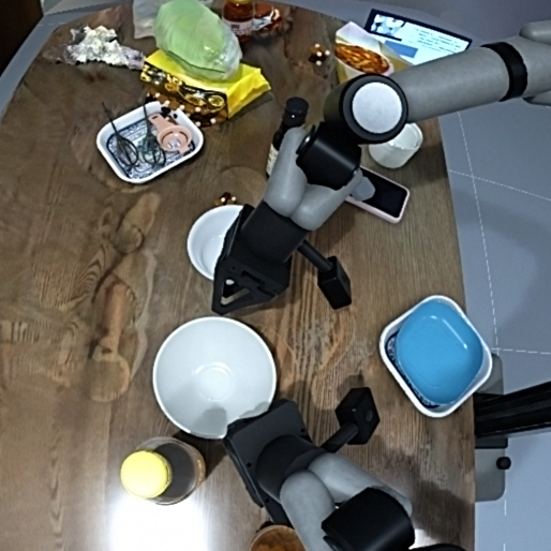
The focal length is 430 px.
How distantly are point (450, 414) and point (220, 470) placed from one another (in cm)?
33.3

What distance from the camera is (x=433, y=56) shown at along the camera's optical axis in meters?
0.830

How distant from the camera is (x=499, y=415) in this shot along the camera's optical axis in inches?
35.44

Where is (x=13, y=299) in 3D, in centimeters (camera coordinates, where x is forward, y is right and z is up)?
(54.9, -38.3, -2.1)

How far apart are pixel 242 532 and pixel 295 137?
451 millimetres

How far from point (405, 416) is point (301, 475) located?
1.019 ft

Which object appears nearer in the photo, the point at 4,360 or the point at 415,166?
the point at 4,360

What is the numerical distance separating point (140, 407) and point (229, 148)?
42.9 cm

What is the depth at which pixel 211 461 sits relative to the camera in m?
0.495

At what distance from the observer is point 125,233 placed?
2.004 feet

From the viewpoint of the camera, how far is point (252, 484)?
33.0 cm

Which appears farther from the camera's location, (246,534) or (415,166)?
(415,166)

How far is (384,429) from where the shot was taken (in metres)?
0.536

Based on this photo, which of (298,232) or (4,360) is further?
(4,360)

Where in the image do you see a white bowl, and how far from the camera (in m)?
(223, 369), 0.537 m

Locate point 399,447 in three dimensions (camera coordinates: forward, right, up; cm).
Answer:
(52.8, 16.5, -23.1)

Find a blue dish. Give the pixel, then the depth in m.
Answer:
(431, 341), 0.581 m

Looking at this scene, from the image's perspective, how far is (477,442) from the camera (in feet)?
3.250

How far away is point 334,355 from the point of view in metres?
0.572
